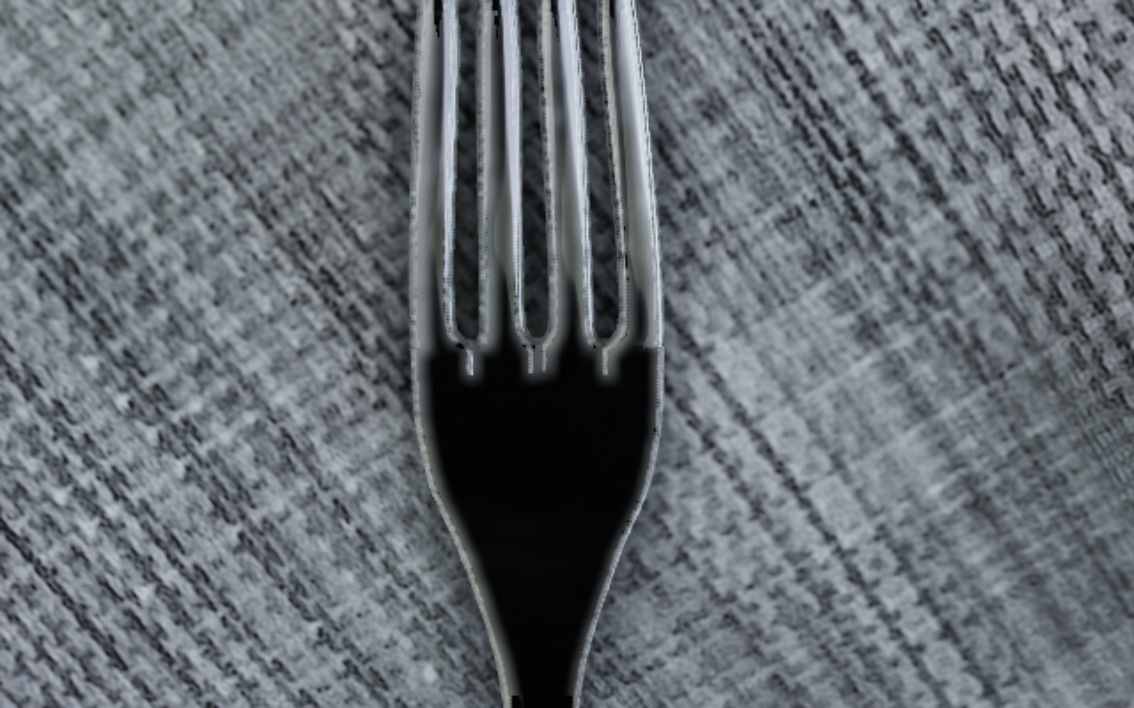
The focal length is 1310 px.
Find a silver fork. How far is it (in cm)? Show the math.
Pixel: (574, 455)
Edge pixels: (411, 353), (664, 353)
Span in pixels = 664 - 411 = 253 px
Physical span ≈ 2.3 cm
Distance = focal length × physical span / span in pixels = 1310 × 2.3 / 253 = 11.9 cm
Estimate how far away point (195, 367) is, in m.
0.126
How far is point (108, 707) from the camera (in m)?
0.136
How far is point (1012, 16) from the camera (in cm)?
11.6
